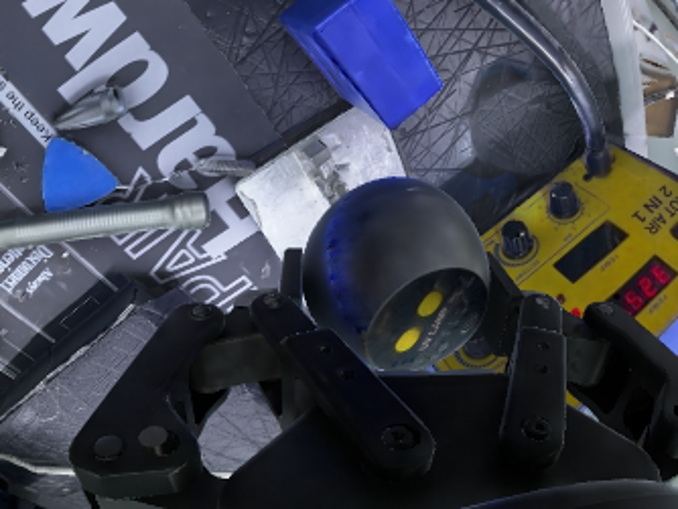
Looking through the camera, the blue block at (x=346, y=47) is about 6.0 in away.
In camera coordinates, the spot at (x=266, y=268) has a depth of 10.0 in.
The blue pry pick at (x=72, y=179) appears at a camera distance of 7.2 in.
Looking through the camera, the spot at (x=98, y=353) is about 8.3 in away.
